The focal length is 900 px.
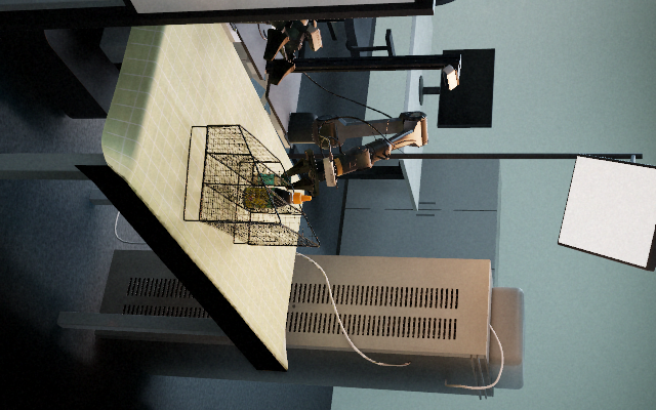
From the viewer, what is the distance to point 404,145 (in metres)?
2.661

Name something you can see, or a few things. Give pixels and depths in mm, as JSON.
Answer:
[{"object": "black wire rack", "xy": [232, 198], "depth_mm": 2221}]

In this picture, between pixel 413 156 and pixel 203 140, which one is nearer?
pixel 203 140

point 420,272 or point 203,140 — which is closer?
point 203,140

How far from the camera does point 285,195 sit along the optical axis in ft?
7.591

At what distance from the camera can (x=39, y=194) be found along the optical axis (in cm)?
284.3

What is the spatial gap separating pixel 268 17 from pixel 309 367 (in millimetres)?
1765

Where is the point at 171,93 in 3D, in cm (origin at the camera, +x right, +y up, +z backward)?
(-34.7, 24.7, -199.0)

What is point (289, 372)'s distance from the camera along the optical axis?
132.13 inches

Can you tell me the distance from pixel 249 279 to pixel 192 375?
1189mm

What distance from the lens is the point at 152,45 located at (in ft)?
6.348

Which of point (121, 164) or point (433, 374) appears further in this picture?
point (433, 374)

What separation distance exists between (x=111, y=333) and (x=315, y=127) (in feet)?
3.570

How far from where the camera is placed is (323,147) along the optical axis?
279.7cm

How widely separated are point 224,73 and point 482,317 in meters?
1.208

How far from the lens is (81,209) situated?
3100 millimetres

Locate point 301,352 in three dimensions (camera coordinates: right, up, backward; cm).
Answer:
(-9.0, -50.6, -308.8)

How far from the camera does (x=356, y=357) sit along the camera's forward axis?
3.067 m
